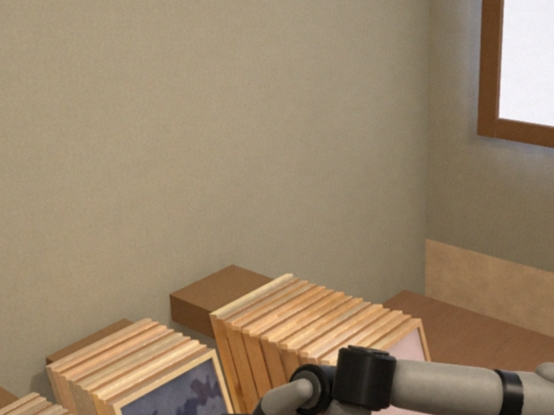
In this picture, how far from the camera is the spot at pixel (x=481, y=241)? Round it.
2.2 m.
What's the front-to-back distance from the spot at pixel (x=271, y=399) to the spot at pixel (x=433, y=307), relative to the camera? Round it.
1.2 m.
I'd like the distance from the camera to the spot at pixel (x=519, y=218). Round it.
2.1 m.
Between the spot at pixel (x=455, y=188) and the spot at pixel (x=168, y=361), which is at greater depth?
The spot at pixel (x=455, y=188).
